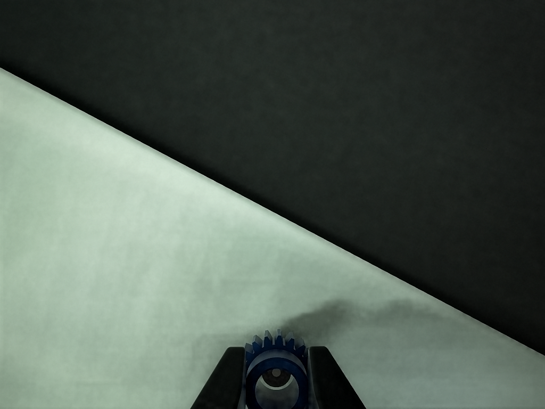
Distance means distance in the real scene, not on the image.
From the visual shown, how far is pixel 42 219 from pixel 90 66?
2.06 inches

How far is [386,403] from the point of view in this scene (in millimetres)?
145

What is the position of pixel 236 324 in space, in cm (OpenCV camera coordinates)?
(-1.1, 3.6, 14.7)

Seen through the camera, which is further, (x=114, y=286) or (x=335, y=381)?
(x=114, y=286)

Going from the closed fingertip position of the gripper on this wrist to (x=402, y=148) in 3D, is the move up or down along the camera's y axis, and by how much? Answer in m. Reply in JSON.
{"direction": "up", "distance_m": 0.055}

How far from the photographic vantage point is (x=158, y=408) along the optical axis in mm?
145

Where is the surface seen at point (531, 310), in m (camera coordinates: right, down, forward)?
(0.081, 0.033, 0.154)

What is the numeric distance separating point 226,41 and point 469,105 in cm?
8.2

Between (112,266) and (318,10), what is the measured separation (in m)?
0.106

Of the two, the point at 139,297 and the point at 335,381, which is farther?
the point at 139,297

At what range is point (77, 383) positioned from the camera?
14.6 cm

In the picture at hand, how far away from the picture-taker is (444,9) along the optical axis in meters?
0.163

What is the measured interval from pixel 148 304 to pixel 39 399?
42 mm

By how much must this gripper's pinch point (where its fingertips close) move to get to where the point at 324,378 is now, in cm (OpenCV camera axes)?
(1.1, -0.1, -1.5)

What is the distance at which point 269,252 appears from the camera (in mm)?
149

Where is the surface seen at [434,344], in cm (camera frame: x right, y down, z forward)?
(4.8, 4.2, 14.7)

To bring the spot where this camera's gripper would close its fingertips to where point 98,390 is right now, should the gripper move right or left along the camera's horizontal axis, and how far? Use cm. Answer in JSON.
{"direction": "left", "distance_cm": 5.1}

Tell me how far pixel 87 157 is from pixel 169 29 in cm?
5.0

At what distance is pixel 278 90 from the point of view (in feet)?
0.527

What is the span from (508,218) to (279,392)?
0.090m

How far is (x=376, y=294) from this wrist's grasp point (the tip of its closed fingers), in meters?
0.046

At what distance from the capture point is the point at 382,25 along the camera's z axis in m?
0.163

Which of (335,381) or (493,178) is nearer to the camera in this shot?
(335,381)

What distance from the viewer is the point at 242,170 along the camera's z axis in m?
0.158

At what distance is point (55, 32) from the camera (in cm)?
16.3
